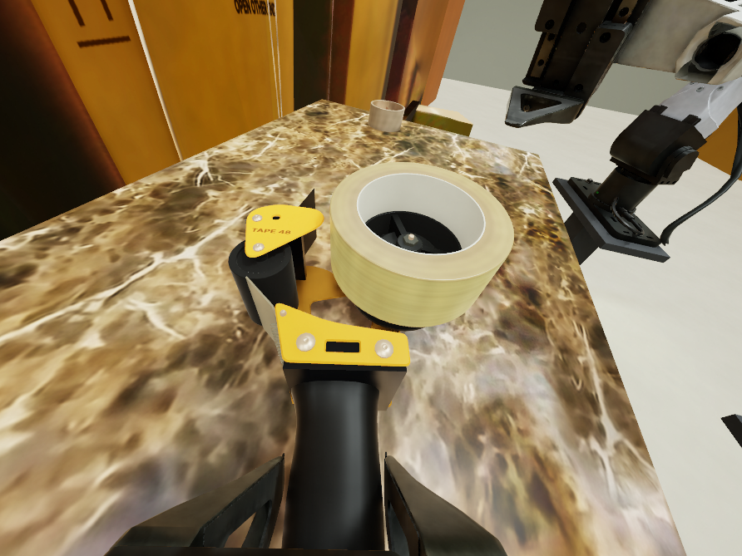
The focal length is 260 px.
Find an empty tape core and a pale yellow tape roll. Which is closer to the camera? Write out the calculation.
Empty tape core: at (393, 116), depth ≈ 62.0 cm
Pale yellow tape roll: at (418, 281), depth ≈ 12.6 cm
Compare the depths: 12.6 < 62.0
Closer: pale yellow tape roll
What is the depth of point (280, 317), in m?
0.125
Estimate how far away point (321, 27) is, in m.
1.230
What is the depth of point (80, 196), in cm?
65.0
